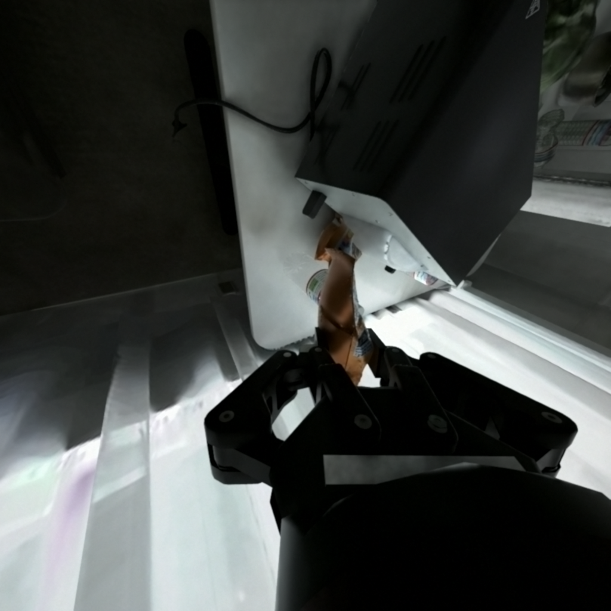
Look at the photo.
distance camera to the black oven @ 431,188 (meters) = 0.226
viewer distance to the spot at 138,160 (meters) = 0.751
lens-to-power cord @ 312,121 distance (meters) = 0.297
